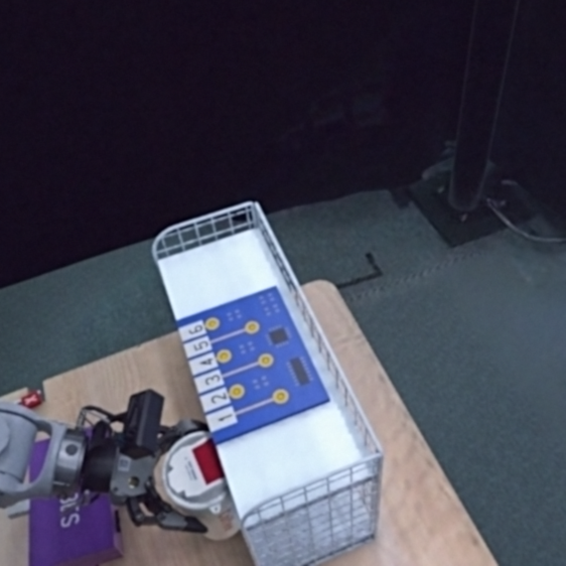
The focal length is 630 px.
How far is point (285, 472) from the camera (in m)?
0.669
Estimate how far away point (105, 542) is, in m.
0.796
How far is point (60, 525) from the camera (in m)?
0.816
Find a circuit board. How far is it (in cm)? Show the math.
Location: (234, 366)
Edge pixels: (195, 383), (302, 341)
Apparent size = sqrt((302 - 195)^2 + (383 - 341)^2) = 115 px
Actual size: about 13.8 cm
Depth = focal length * actual size / apparent size = 630 * 13.8 / 115 = 75.6 cm
